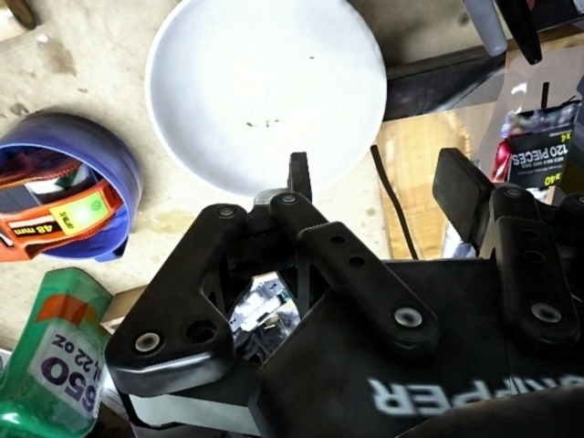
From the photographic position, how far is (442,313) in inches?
3.26

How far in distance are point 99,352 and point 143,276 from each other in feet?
0.27

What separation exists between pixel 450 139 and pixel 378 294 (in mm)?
247

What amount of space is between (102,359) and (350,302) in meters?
0.39

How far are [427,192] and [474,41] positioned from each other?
113mm

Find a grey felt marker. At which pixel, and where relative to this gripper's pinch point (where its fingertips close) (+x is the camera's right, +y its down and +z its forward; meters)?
(493,32), offset (0.050, -0.055, -0.004)

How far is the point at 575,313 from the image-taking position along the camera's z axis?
7.4cm

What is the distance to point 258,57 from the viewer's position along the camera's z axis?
0.27m

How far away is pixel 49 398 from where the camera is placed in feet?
1.07

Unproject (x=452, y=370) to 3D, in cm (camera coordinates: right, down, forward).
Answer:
(2.8, 2.7, 7.1)

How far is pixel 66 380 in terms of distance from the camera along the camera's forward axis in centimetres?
34.6

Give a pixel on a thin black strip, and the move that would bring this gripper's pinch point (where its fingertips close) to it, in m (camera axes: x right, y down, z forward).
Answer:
(403, 223), offset (0.063, 0.025, 0.176)

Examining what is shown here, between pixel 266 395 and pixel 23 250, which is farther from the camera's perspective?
pixel 23 250

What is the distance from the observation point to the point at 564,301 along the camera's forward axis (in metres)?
0.08

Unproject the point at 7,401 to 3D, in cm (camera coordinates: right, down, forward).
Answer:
(-21.5, 13.8, 30.3)

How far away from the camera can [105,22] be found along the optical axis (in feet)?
0.83

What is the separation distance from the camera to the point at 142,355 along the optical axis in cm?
7.3

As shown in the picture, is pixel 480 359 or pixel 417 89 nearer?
pixel 480 359
